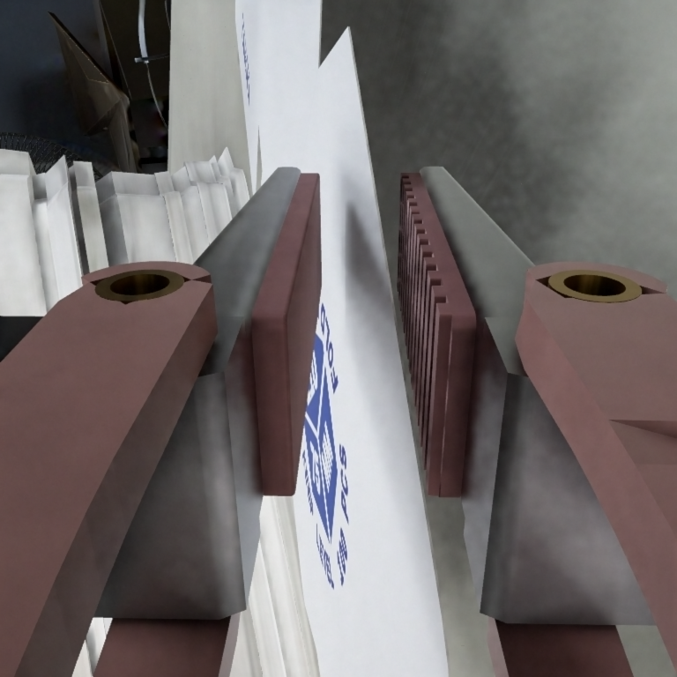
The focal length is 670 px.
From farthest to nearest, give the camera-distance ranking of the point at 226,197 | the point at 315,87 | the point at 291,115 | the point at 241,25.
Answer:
the point at 226,197
the point at 241,25
the point at 291,115
the point at 315,87

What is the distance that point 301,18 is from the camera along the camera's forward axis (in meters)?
0.140

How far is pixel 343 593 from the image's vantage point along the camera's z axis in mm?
145

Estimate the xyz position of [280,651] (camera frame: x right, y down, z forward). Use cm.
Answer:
(-2.8, 15.0, 32.0)

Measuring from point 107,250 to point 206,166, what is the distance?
0.298 ft

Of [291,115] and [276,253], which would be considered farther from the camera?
[291,115]

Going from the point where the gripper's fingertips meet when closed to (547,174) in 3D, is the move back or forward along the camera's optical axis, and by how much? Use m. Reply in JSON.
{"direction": "forward", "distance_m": 0.032}

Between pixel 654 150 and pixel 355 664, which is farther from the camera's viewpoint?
pixel 355 664

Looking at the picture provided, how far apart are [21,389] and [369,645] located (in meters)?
0.103

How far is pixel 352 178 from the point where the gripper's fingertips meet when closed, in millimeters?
9

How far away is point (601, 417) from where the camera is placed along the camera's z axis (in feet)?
0.103

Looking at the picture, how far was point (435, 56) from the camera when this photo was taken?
0.575 feet

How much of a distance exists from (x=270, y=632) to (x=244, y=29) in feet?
0.922

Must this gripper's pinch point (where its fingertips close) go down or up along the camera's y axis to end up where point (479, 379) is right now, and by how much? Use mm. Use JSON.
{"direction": "down", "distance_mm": 20}

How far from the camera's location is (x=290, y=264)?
0.067 m

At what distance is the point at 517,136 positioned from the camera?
148mm

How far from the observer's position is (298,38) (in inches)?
5.80

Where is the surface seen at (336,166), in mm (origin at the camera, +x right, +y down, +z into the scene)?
(0, -30, 116)

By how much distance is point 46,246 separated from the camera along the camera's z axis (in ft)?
1.218

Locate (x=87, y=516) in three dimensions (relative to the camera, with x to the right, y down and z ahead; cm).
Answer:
(-0.9, 0.7, 2.5)

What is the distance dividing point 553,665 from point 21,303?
1.190 ft

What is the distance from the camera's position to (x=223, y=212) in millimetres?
406

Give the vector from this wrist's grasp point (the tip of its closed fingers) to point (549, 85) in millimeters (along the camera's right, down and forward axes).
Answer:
(39, -34, 27)

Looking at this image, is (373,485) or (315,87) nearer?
(373,485)

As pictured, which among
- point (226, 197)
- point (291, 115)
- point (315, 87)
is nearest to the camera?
point (315, 87)

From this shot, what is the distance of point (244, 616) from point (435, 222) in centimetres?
29.3
